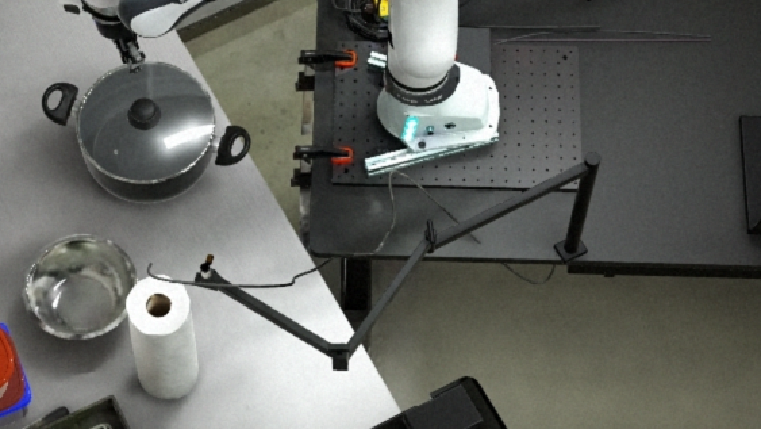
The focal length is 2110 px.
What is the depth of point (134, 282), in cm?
363.6
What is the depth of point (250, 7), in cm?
503.6
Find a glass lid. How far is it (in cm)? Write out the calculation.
Location: (157, 108)
Edge pixels: (75, 122), (214, 122)
Apparent size = 214 - 75 = 139 px
Physical size ≈ 24.7 cm
Distance from the camera = focal length * physical size / apparent size = 2110 * 24.7 / 139 = 374.9 cm
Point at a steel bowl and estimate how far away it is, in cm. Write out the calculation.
Location: (60, 283)
Edge pixels: (61, 338), (94, 235)
Apparent size = sqrt((94 - 61)^2 + (338 - 235)^2) = 108 px
Physical size ≈ 19.6 cm
Distance from the camera = focal length * physical size / apparent size = 2110 * 19.6 / 108 = 382.9 cm
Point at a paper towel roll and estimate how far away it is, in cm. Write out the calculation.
Location: (150, 321)
Edge pixels: (131, 342), (194, 333)
Apparent size = sqrt((194 - 131)^2 + (342 - 333)^2) = 64 px
Physical size ≈ 10.4 cm
Distance from the camera = focal length * physical size / apparent size = 2110 * 10.4 / 64 = 342.9 cm
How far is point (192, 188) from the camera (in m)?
3.806
